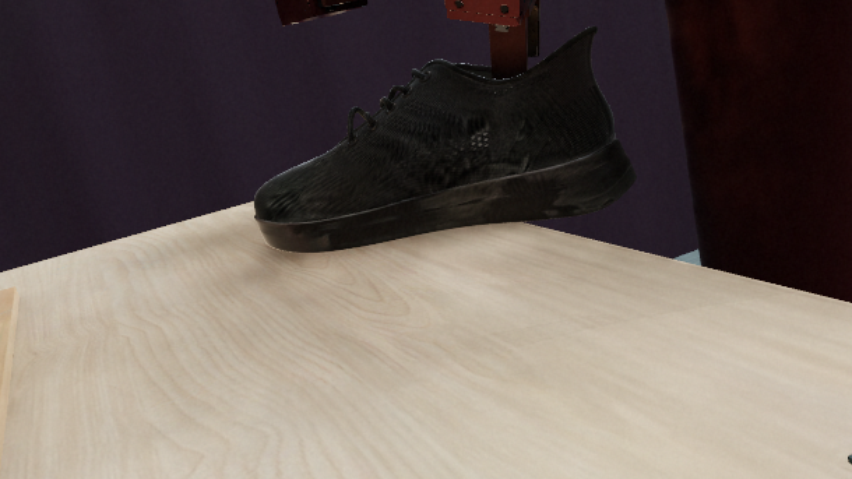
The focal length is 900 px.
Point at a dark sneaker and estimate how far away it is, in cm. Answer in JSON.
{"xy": [544, 161], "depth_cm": 56.9}
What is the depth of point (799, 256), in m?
0.635
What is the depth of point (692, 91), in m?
0.641
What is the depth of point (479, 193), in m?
0.593
